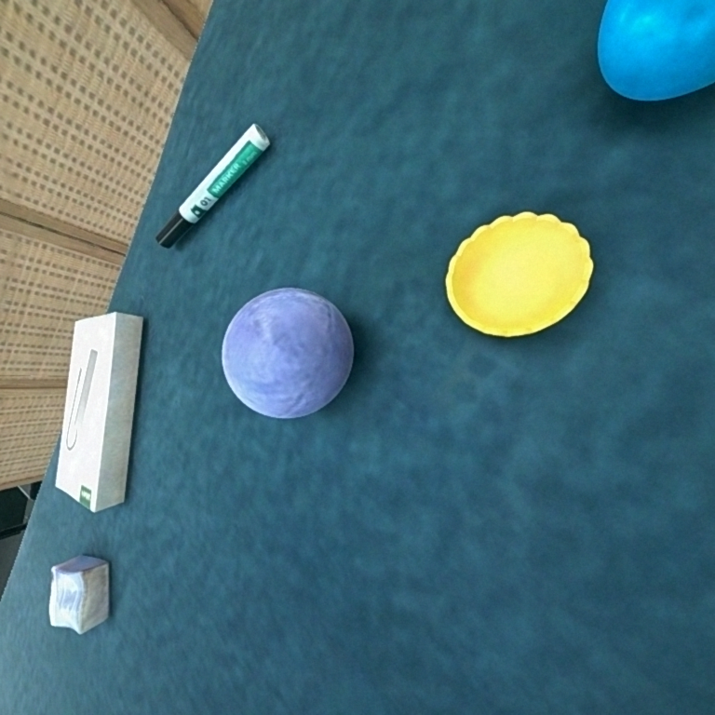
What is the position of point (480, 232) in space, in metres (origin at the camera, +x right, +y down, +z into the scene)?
(0.050, -0.050, 0.102)

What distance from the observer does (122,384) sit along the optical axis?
25.5 centimetres

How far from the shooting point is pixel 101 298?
27.70 inches

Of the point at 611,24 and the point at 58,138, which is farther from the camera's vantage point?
the point at 58,138

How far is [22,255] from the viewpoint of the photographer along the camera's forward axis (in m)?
0.56

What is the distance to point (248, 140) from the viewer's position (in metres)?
0.19

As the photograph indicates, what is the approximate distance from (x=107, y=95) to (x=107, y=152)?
9.6 cm

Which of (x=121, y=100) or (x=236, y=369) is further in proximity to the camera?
(x=121, y=100)

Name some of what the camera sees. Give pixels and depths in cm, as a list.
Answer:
- white flat box (100,376): 25.6 cm
- white marker (195,208): 22.1 cm
- purple ball (293,331): 10.0 cm
- yellow scalloped shell (492,276): 11.5 cm

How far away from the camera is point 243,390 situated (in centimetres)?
10.6

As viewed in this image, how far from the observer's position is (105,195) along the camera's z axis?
56.0cm

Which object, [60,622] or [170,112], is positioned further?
[170,112]

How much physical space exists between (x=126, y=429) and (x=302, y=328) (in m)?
0.28

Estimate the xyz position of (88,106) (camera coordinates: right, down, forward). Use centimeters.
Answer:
(-47.5, -44.4, 45.1)

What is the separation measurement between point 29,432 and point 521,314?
1.36 meters

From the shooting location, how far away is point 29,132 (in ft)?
1.46

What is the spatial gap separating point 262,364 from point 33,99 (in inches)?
28.74

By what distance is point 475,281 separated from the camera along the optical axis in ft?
0.38
